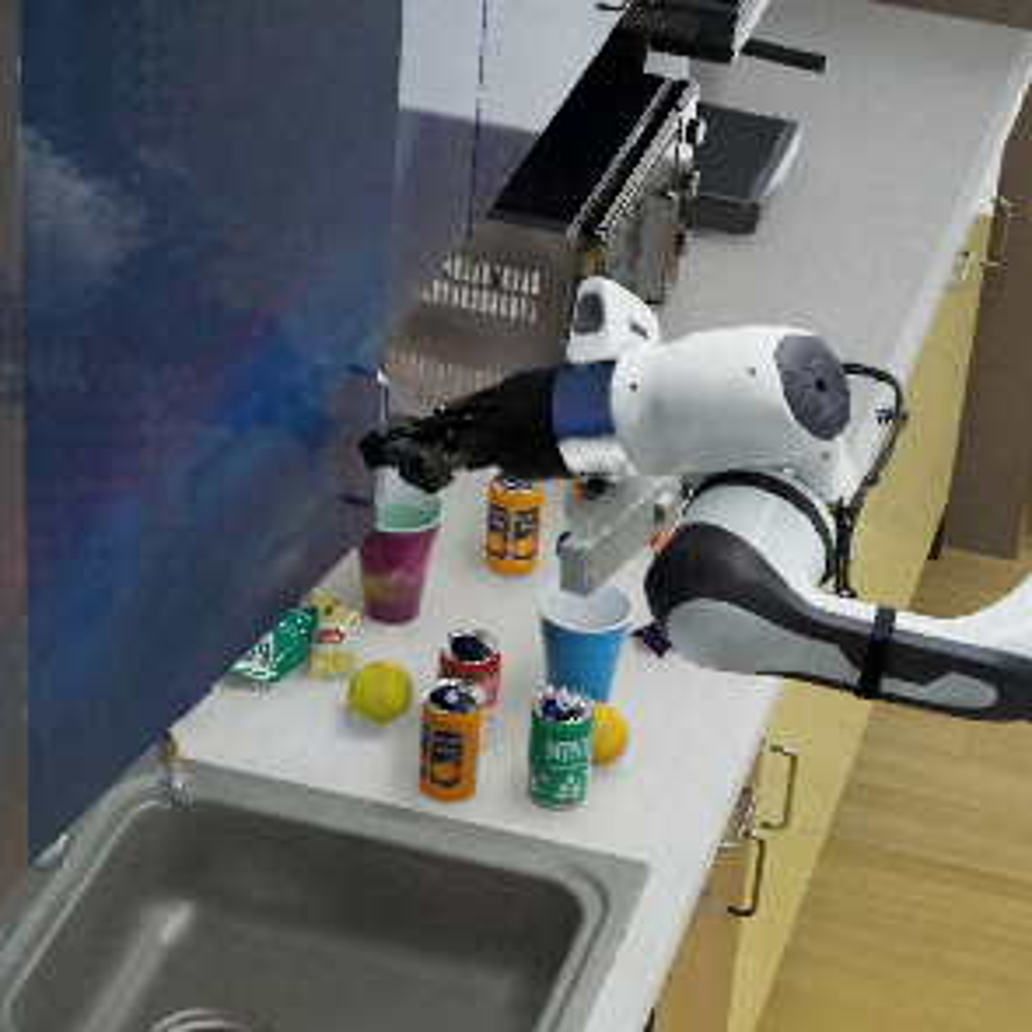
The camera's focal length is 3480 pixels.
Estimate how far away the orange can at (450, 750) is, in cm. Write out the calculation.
True size ≈ 11.3 cm
Endpoints: (447, 804), (455, 679)
Size in the image = sqrt((455 - 447)^2 + (804 - 679)^2) = 125 px
Depth = focal length * true size / size in the image = 3480 * 11.3 / 125 = 314.6 cm
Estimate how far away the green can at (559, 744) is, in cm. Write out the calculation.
True size ≈ 11.3 cm
Endpoints: (554, 810), (565, 686)
Size in the image = sqrt((565 - 554)^2 + (810 - 686)^2) = 124 px
Depth = focal length * true size / size in the image = 3480 * 11.3 / 124 = 317.1 cm
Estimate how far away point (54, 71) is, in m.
1.850
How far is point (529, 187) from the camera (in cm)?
360.6
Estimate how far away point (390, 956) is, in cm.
313.0
